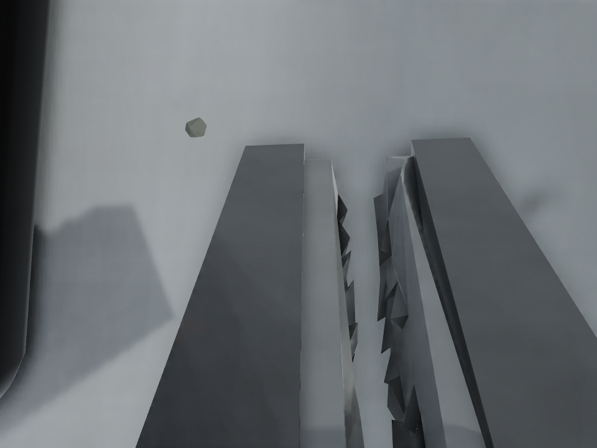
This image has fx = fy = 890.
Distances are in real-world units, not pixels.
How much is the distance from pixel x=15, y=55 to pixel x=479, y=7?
Approximately 0.050 meters

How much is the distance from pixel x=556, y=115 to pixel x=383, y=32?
Approximately 0.021 meters

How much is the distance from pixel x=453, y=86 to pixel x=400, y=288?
Approximately 0.051 meters

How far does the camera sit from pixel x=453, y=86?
Approximately 0.099 meters

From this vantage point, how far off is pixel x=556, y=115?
Approximately 0.098 meters

